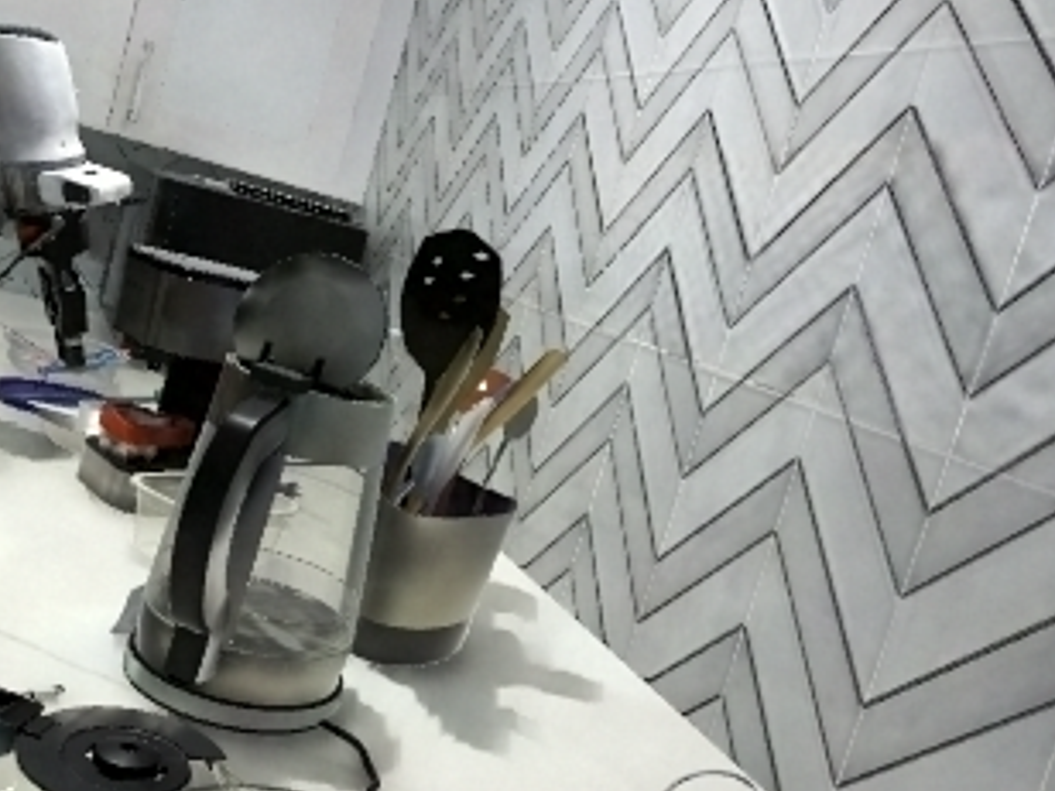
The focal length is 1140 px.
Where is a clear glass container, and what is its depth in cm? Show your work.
Position in the image: (217, 594)
Endpoints: (221, 698), (363, 270)
Size in the image = √((363 - 221)² + (698 - 270)²) = 451 px
True size ≈ 29.7 cm
Distance = focal length × true size / size in the image = 1140 × 29.7 / 451 = 75.1 cm
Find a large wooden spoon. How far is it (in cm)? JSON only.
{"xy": [447, 392], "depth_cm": 85.9}
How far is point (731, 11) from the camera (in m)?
1.187
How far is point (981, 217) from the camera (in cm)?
82.2
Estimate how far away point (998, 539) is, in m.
0.752
